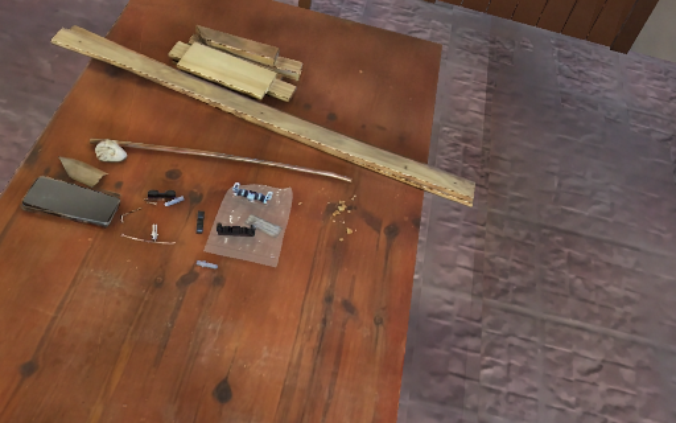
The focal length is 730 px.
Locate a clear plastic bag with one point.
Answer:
(250, 212)

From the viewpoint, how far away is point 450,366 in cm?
209.9

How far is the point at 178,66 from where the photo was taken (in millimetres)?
1538

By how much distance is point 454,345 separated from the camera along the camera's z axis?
7.051 feet

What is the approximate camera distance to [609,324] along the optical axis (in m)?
2.31

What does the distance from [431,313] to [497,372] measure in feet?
0.84

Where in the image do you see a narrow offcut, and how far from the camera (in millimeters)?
(279, 91), 1556 millimeters

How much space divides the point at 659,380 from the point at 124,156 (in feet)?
5.65

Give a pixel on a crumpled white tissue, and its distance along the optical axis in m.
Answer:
(103, 151), 1.356 m

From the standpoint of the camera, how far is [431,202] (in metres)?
2.51

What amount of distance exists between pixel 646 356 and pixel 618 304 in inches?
7.48

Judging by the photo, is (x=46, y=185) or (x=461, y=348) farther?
(x=461, y=348)

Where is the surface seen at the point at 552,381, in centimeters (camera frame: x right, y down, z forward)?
(63.0, 49.8, 212.9)

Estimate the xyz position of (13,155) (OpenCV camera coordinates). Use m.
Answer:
(-1.035, -0.179, 2.317)

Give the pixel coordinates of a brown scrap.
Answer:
(75, 165)

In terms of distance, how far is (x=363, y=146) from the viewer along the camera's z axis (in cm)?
149.2

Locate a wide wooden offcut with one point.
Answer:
[198,57]

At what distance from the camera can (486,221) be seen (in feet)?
8.21

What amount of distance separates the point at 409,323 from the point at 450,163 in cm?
73.6

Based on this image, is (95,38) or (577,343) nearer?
(95,38)

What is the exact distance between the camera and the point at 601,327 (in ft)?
7.52

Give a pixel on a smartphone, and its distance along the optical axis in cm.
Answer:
(99,213), 127.2 cm

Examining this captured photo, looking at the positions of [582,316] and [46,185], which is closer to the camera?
[46,185]
